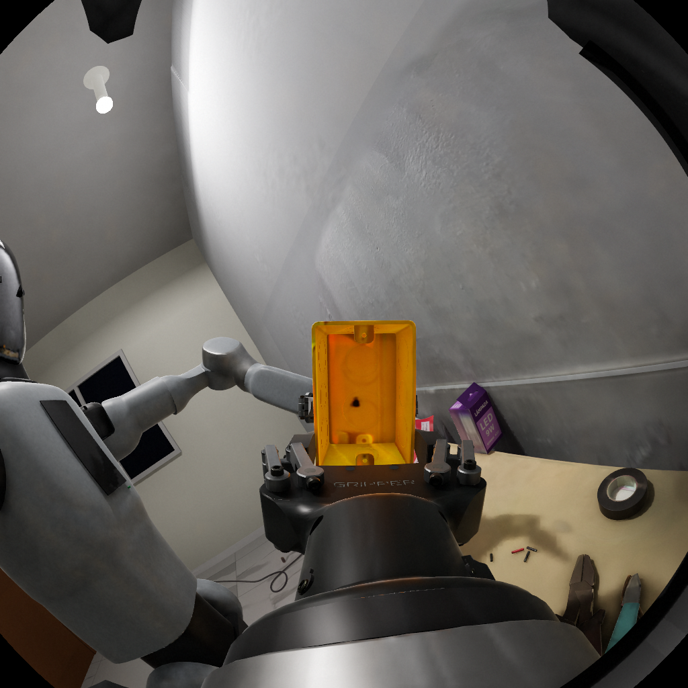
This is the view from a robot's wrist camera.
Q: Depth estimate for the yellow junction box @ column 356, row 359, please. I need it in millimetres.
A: 239
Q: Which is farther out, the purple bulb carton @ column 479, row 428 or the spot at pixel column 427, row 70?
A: purple bulb carton @ column 479, row 428
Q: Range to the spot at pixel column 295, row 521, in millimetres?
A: 96
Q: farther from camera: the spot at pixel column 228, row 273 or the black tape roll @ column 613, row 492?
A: spot at pixel column 228, row 273
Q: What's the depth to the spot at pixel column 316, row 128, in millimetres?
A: 526
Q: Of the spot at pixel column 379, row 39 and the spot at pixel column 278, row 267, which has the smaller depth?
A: spot at pixel column 379, row 39
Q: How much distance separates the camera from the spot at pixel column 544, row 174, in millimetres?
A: 257
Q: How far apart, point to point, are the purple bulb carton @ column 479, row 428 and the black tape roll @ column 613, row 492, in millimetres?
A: 276
